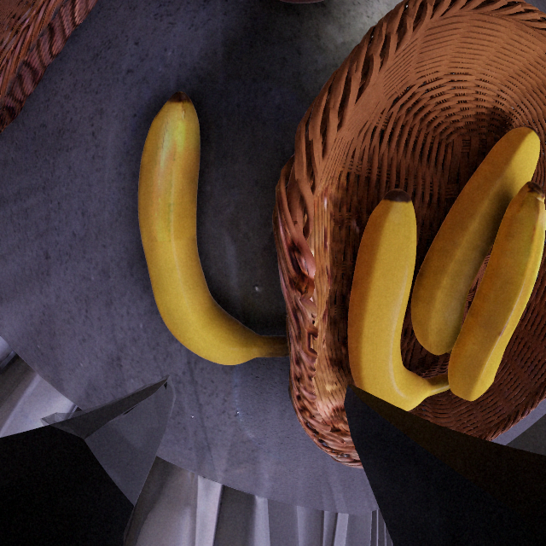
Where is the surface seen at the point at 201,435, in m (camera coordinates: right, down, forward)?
(-0.095, 0.217, 0.302)

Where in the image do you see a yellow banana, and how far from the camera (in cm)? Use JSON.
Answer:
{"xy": [165, 161], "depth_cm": 13.0}

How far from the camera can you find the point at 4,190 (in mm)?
170

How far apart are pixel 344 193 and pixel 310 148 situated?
8.4 centimetres

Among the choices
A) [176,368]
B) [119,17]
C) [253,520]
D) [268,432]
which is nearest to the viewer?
[119,17]

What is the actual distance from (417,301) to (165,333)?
0.686ft

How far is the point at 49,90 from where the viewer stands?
132 mm

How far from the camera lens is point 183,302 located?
16.6 cm

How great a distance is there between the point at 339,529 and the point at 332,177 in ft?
2.56

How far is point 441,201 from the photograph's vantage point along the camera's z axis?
155 millimetres

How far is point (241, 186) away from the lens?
16.8 cm

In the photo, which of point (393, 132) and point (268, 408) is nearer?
point (393, 132)

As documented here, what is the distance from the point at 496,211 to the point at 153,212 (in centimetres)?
20.6

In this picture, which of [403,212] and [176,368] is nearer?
[403,212]

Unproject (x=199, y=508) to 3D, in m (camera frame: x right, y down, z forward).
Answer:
(-0.130, 0.415, 0.330)

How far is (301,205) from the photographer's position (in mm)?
96

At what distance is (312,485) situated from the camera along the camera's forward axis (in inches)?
14.50

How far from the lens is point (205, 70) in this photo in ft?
0.44
